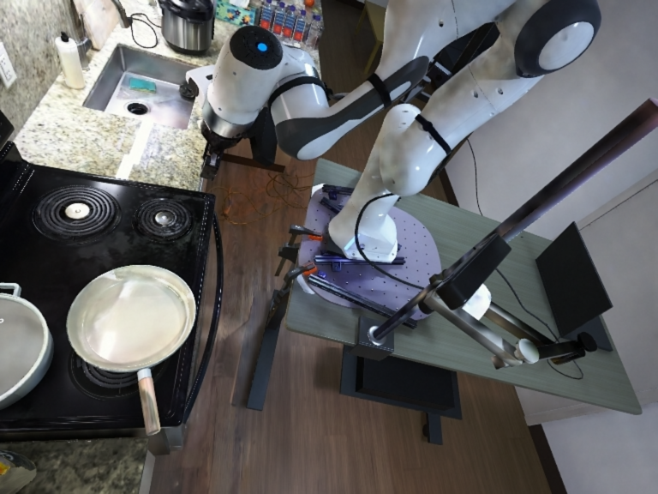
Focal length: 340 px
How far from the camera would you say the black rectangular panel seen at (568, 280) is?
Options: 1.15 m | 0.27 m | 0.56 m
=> 1.15 m
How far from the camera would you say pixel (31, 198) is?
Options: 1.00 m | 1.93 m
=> 1.00 m
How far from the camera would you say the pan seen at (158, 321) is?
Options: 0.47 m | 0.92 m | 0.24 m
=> 0.92 m
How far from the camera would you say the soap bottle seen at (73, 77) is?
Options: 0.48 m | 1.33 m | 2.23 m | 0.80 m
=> 1.33 m
